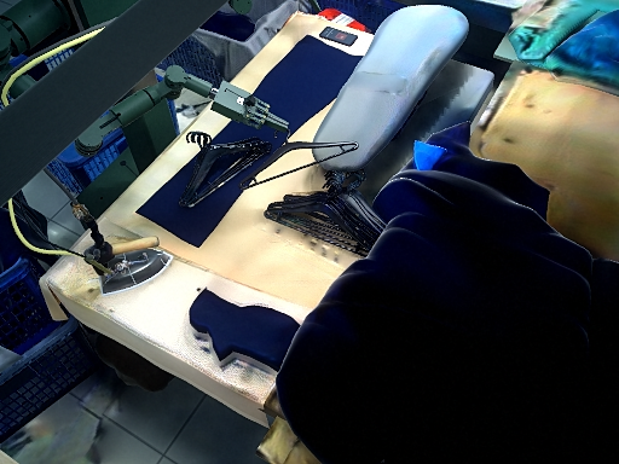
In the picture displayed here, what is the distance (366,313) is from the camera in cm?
148.7

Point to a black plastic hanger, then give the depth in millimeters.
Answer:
(298, 145), 1713 millimeters

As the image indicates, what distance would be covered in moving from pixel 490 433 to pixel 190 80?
3.990 feet

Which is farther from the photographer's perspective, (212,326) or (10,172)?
(212,326)

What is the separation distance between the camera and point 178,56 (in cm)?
330.9

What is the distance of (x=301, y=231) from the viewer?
180.6cm

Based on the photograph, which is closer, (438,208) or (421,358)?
(421,358)

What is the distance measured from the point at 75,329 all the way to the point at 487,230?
1.465 metres

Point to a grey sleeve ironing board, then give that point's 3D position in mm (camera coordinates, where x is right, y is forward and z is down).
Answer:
(415, 56), at (366, 2004, -608)

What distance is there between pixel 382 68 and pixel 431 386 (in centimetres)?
110.9

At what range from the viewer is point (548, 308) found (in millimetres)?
1492

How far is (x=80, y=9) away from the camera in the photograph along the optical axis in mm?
1619

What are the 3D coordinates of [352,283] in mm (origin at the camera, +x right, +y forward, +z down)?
(114, 1544, 137)

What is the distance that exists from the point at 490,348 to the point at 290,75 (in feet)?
4.294

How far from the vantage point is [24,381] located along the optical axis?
2084 millimetres

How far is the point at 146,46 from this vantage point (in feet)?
1.399

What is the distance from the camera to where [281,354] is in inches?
60.29

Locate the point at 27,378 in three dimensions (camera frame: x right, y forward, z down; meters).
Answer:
(-1.016, 2.085, 0.528)

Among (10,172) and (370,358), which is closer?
(10,172)
